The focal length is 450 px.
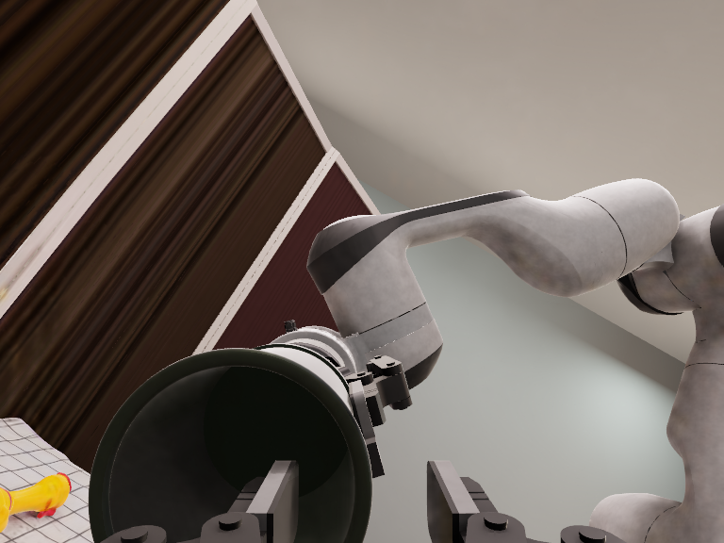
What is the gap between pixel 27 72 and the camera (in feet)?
2.556

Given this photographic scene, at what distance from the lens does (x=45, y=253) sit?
832mm

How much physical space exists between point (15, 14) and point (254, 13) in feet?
1.569

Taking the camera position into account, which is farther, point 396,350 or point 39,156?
point 39,156

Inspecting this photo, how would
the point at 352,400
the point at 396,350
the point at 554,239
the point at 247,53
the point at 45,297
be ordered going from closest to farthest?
the point at 352,400 → the point at 396,350 → the point at 554,239 → the point at 45,297 → the point at 247,53

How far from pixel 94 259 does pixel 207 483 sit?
2.832ft

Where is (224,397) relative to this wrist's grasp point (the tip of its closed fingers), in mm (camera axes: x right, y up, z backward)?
(-72, 4, -98)

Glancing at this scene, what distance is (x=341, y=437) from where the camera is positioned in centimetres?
23.4

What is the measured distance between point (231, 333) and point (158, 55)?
0.730 metres

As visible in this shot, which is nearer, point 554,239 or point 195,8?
point 554,239

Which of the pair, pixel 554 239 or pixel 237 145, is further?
pixel 237 145

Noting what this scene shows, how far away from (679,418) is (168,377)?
544 millimetres

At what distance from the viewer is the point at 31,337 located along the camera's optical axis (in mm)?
862

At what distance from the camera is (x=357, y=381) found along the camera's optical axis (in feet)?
0.792

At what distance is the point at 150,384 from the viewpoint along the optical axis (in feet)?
0.467

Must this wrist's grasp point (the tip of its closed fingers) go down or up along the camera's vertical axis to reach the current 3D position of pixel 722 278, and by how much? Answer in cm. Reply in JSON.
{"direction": "up", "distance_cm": 6.2}

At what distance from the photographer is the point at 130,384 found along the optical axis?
1.089 metres

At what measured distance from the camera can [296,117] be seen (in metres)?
1.287

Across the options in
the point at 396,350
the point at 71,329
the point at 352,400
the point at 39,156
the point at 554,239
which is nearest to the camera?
the point at 352,400

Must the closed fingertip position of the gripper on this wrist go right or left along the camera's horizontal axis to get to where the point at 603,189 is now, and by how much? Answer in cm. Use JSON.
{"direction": "right", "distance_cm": 27.4}

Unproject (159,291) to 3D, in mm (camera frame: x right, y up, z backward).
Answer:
(-487, -49, -1080)

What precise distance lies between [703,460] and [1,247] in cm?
104.5

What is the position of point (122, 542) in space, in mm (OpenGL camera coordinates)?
(-48, -55, -90)

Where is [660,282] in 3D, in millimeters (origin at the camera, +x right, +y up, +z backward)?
(358, -13, -539)

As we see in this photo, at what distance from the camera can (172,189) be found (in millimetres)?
1028

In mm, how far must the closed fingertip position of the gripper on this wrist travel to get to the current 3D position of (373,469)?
217

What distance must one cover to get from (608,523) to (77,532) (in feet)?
2.240
